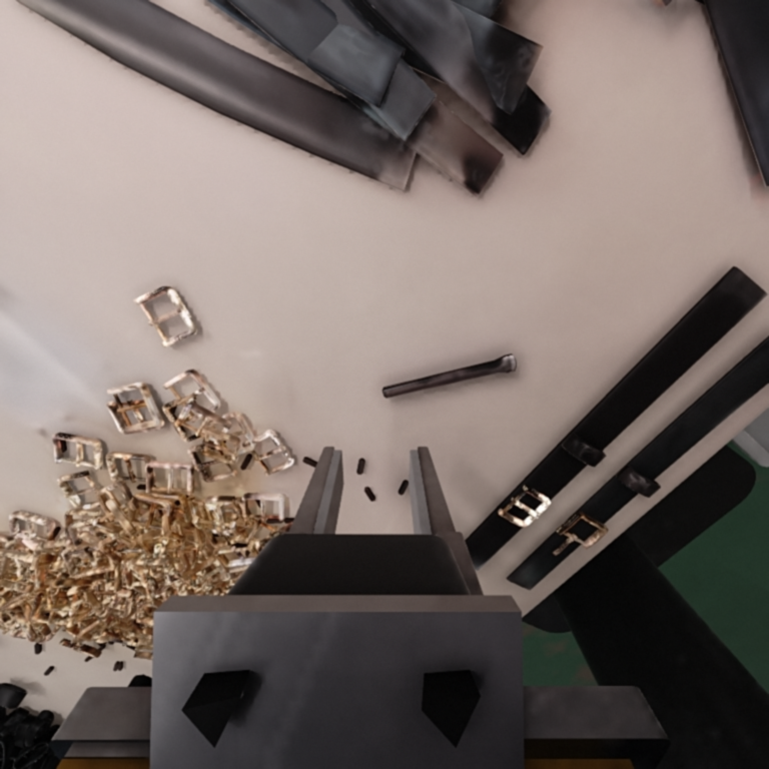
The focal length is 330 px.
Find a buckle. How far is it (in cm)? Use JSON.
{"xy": [182, 309], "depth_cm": 14.8}
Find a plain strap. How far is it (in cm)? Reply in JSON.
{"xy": [438, 18], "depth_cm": 10.5}
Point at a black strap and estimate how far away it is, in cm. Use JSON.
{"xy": [605, 415], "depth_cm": 16.5}
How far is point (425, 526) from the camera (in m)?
0.09
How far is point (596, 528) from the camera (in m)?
0.19
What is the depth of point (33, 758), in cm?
26.2
